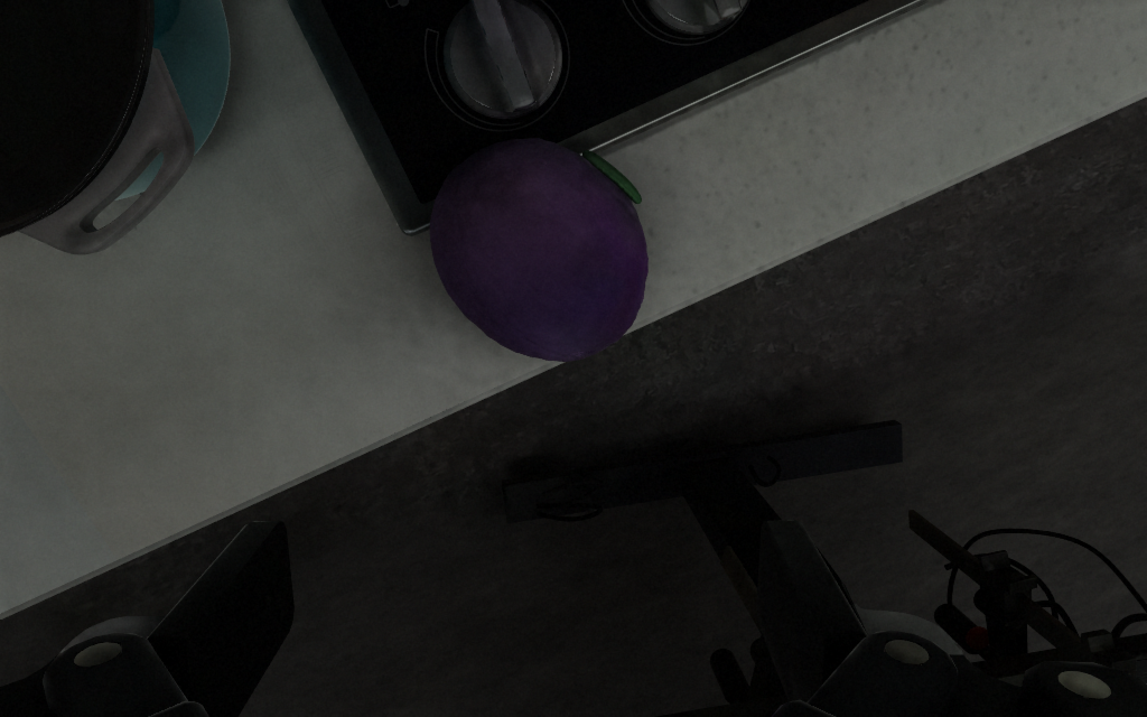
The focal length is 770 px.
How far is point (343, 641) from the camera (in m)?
1.288
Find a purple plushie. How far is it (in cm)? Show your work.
Location: (541, 278)
Opposite edges: (430, 222), (647, 275)
Apparent size = √((647 − 430)² + (275 − 222)²) = 223 px
Real size ≈ 7.4 cm
Distance = focal length × real size / apparent size = 770 × 7.4 / 223 = 25.6 cm
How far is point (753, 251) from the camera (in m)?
0.308
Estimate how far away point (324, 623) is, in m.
1.277
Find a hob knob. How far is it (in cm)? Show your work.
Location: (501, 70)
Opposite edges: (443, 59), (562, 59)
Apparent size = 562 − 443 = 119 px
Real size ≈ 4.2 cm
Distance = focal length × real size / apparent size = 770 × 4.2 / 119 = 27.2 cm
